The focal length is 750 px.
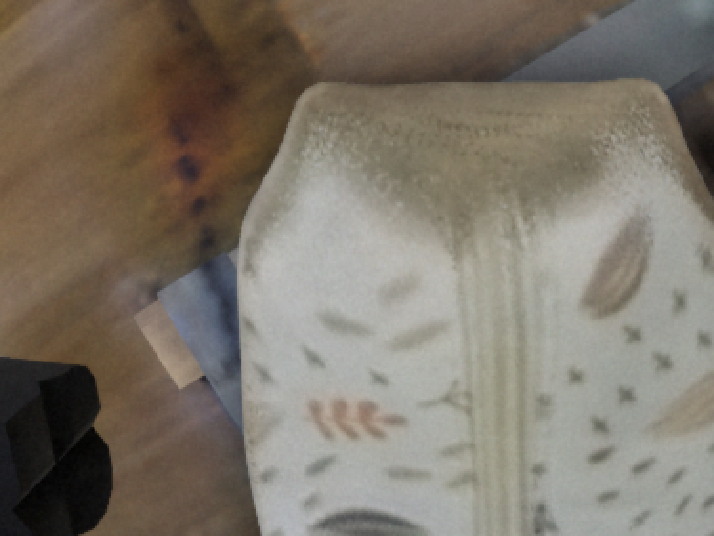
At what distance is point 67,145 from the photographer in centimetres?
13.6

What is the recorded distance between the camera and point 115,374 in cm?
14.2

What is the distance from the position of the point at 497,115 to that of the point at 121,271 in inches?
2.96

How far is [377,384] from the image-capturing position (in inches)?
4.59

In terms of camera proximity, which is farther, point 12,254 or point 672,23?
point 12,254

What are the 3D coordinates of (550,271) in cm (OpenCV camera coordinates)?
(2.8, 0.1, 10.7)

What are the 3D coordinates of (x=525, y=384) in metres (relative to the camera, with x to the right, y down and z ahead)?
(0.026, 0.018, 0.112)

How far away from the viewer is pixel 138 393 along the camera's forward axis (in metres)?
0.142

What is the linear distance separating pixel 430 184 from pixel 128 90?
0.061 m

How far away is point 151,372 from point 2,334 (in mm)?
34

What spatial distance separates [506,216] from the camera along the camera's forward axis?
0.356 feet

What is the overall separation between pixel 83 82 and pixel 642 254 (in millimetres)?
104

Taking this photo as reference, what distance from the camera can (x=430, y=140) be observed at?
11.5 centimetres

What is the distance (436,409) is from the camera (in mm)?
116

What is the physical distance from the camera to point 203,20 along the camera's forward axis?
0.423 ft

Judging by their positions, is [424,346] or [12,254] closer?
[424,346]
